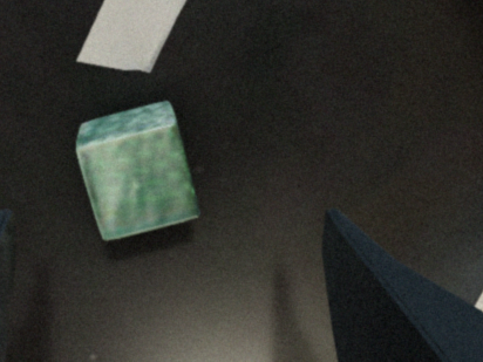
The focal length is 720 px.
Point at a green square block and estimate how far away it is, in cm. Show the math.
Position in the image: (127, 170)
Endpoints: (85, 184), (186, 158)
Apparent size = √((186 - 85)² + (184 - 158)²) = 104 px
Real size ≈ 2.9 cm
Depth = focal length · real size / apparent size = 720 · 2.9 / 104 = 20.1 cm
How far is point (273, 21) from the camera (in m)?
0.220
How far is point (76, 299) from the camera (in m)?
0.244
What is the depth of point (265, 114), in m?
0.228
